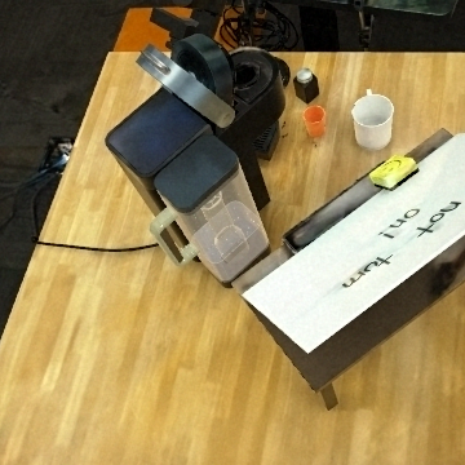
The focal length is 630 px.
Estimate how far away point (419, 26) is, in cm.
220.4
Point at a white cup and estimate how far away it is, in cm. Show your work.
Pixel: (370, 129)
Edge pixels: (368, 149), (374, 94)
Apparent size = √((374 − 368)² + (149 − 94)²) = 55 px
Real size ≈ 10.1 cm
Depth = focal length × real size ÷ apparent size = 630 × 10.1 ÷ 55 = 115.7 cm
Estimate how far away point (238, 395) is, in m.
1.044
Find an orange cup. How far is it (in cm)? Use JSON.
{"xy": [311, 116], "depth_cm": 122.5}
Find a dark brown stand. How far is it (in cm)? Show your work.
Pixel: (337, 211)
Edge pixels: (286, 246), (373, 182)
Apparent size = √((373 − 286)² + (246 − 182)²) = 108 px
Real size ≈ 16.0 cm
Depth = focal length × real size ÷ apparent size = 630 × 16.0 ÷ 108 = 93.3 cm
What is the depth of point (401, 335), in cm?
101.7
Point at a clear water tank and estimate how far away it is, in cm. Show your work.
Pixel: (239, 234)
Edge pixels: (162, 250), (258, 213)
Apparent size = √((258 − 162)² + (250 − 213)²) = 103 px
Real size ≈ 17.1 cm
Depth = focal length × real size ÷ apparent size = 630 × 17.1 ÷ 103 = 104.6 cm
